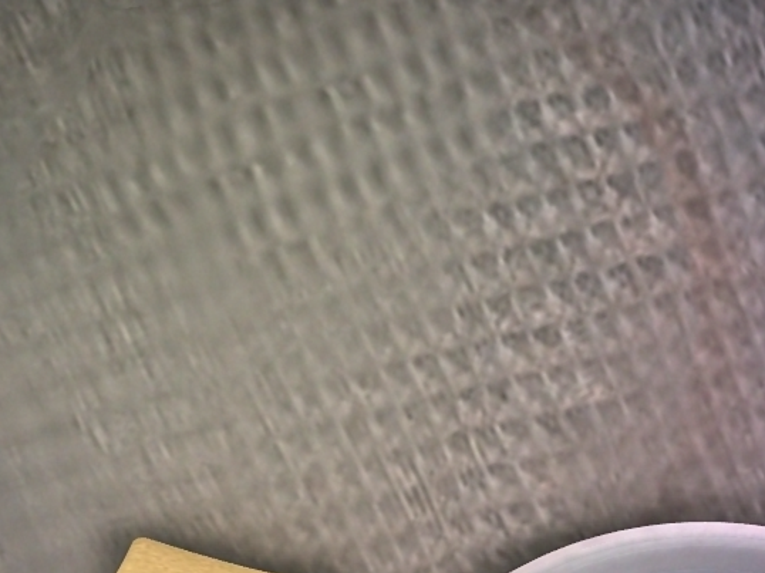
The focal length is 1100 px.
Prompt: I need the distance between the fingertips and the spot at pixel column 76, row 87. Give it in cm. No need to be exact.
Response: 18

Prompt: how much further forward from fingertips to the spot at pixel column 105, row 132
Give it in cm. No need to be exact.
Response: 16

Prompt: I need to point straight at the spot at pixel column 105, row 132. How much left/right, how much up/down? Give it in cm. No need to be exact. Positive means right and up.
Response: (-6, +4)

